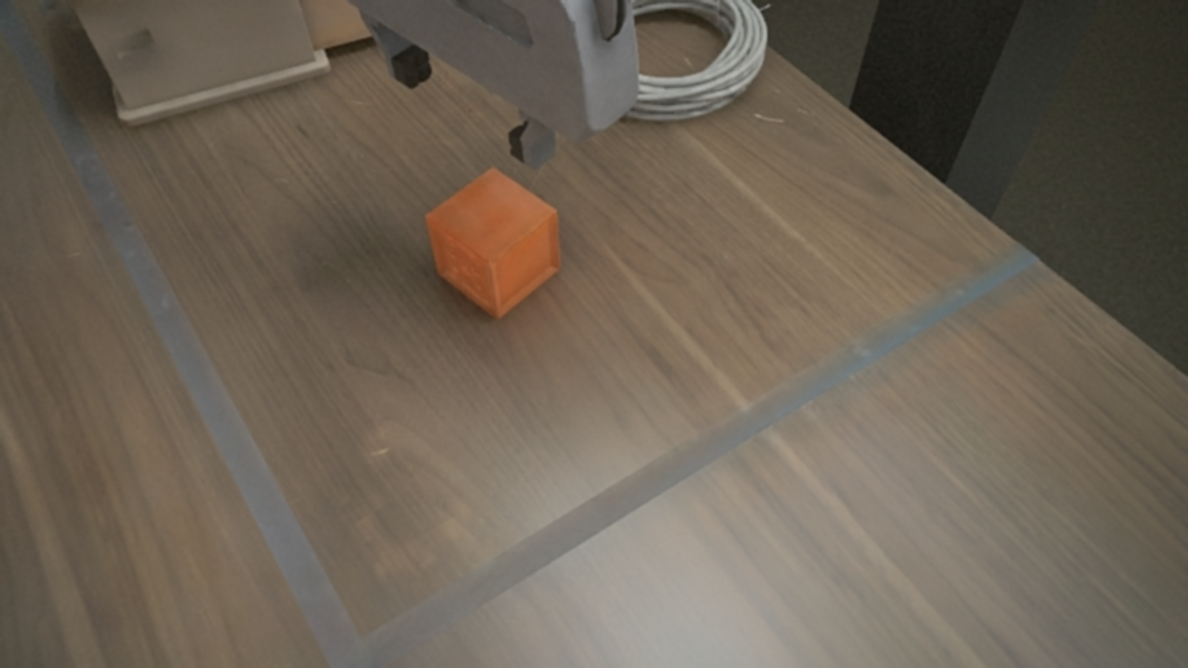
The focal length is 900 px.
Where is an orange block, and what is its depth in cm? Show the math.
Position in the image: (495, 232)
Edges: (457, 193), (536, 289)
Size in pixels = sqrt((536 - 457)^2 + (289 - 193)^2) = 124 px
True size ≈ 7.4 cm
Depth = focal length * true size / size in pixels = 900 * 7.4 / 124 = 53.7 cm
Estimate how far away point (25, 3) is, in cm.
72.4
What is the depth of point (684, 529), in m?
0.458
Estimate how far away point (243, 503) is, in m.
0.468
